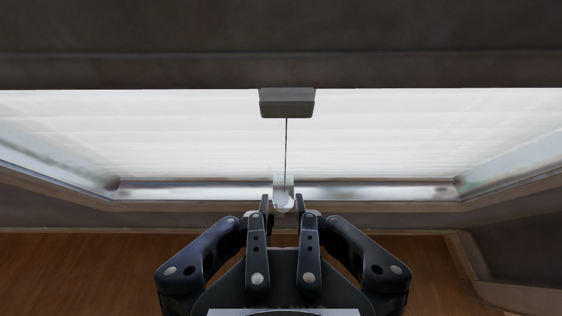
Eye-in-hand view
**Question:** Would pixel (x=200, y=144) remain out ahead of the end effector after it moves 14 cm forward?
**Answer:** no

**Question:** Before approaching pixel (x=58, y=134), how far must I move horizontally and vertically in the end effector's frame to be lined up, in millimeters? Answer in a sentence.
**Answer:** To line the gripper up with pixel (x=58, y=134) in its own frame, it should move 287 mm to the left and 62 mm up.

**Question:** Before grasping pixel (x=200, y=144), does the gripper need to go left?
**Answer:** yes

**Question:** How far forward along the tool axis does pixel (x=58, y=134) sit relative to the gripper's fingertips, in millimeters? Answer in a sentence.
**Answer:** The gripper's remaining advance to be level with pixel (x=58, y=134) is 59 mm.

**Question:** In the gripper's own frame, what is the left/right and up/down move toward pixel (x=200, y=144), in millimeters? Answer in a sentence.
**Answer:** To center pixel (x=200, y=144) on the tool axis, the gripper moves 116 mm to the left and 44 mm up.

